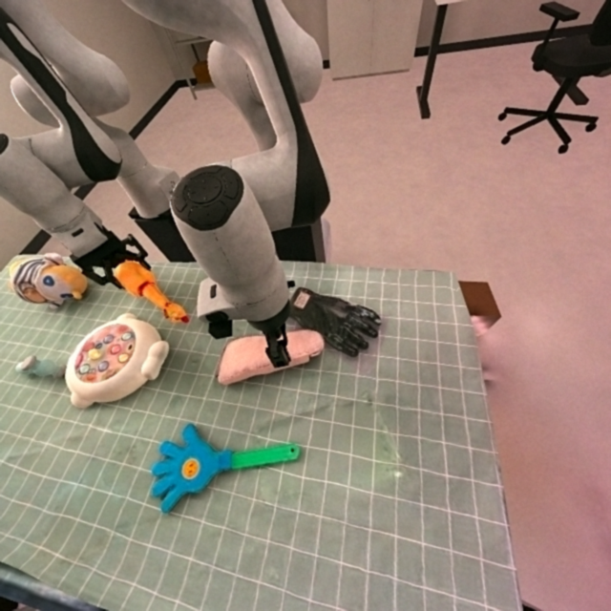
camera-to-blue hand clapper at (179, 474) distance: 18.3 in
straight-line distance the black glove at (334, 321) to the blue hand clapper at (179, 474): 16.1 in
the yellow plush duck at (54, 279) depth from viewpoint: 26.8 in
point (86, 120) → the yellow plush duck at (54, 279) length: 16.8 in
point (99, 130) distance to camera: 19.6 in
